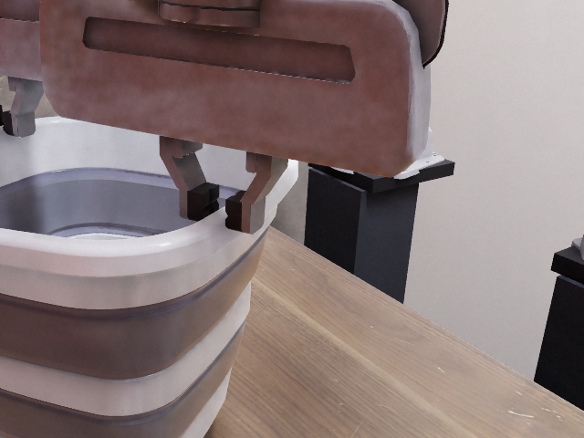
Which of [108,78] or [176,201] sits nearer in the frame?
[108,78]

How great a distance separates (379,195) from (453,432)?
618 millimetres

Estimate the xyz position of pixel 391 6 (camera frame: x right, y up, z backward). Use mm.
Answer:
(41, 86, -269)

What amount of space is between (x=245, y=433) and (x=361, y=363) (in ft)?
0.483

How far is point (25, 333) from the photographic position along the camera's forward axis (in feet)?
1.172

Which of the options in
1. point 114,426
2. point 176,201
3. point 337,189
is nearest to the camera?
point 114,426

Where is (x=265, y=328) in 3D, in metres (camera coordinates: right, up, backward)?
(-0.027, -0.112, -0.678)

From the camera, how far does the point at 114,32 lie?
325 mm

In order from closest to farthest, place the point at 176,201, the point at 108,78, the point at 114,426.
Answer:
the point at 108,78 < the point at 114,426 < the point at 176,201

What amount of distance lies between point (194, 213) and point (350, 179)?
792 millimetres

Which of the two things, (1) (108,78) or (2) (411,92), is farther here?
(1) (108,78)

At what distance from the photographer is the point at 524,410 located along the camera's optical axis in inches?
22.63

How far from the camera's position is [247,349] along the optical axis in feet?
2.102

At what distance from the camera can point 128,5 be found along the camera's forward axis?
0.306 meters

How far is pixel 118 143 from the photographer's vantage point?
53.5cm

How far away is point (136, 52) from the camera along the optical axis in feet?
1.063

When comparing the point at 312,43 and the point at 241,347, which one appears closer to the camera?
the point at 312,43

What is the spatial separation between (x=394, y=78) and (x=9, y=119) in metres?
0.323

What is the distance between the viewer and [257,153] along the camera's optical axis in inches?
12.62

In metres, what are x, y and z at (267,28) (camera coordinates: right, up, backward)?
(-0.011, 0.083, -0.290)

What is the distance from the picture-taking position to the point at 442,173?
1184 mm

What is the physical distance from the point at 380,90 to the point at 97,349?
7.85 inches

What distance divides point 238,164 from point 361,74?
0.774ft
